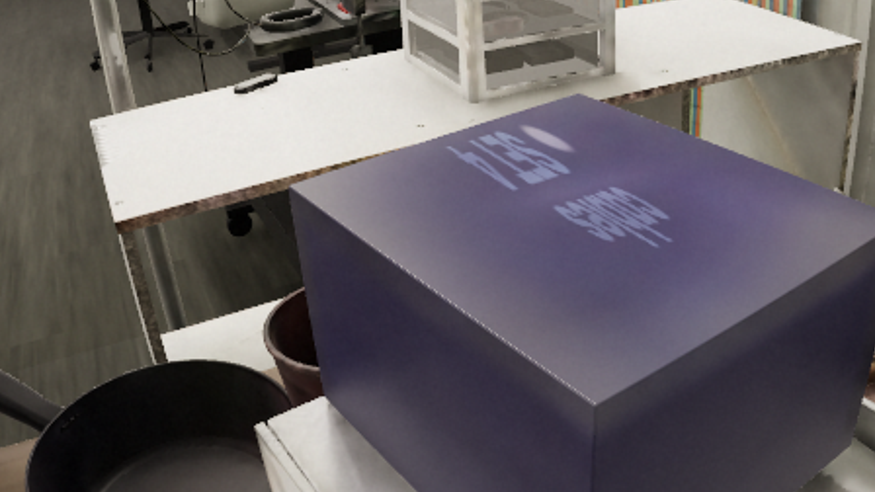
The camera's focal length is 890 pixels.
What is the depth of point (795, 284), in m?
0.258
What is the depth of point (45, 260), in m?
2.407
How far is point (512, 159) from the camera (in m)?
0.349
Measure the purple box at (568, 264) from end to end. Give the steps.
Real size ≈ 20.0 cm
Endpoints: (440, 136), (795, 491)
Size in the image = √((795 - 440)² + (491 - 136)²) = 502 px
